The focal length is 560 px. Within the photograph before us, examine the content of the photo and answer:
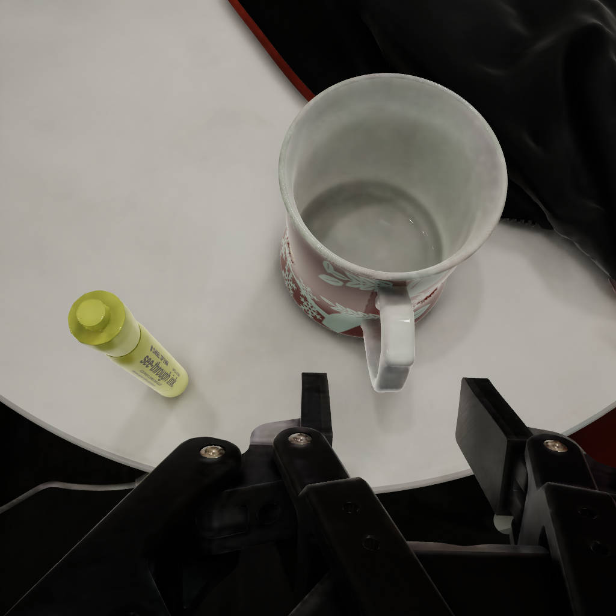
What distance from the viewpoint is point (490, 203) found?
22.3 centimetres

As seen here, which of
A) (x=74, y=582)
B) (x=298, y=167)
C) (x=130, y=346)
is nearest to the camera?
(x=74, y=582)

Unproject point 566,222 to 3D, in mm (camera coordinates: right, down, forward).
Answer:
(137, -45, 293)

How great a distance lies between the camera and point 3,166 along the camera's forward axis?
320mm

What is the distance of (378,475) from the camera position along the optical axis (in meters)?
0.275

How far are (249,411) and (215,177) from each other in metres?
0.136

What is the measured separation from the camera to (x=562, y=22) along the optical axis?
0.292 m

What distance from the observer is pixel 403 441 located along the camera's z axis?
280 mm

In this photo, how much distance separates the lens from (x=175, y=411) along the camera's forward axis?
0.281 m

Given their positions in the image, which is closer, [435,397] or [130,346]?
[130,346]

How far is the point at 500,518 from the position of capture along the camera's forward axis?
0.905 meters

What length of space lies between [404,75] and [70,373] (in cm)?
21.6

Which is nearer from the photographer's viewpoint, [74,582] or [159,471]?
[74,582]

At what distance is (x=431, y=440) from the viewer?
11.05 inches

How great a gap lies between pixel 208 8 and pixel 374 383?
0.276 meters

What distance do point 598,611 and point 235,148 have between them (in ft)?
0.981

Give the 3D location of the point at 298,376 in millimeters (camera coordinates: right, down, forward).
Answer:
(-5, 36, 288)
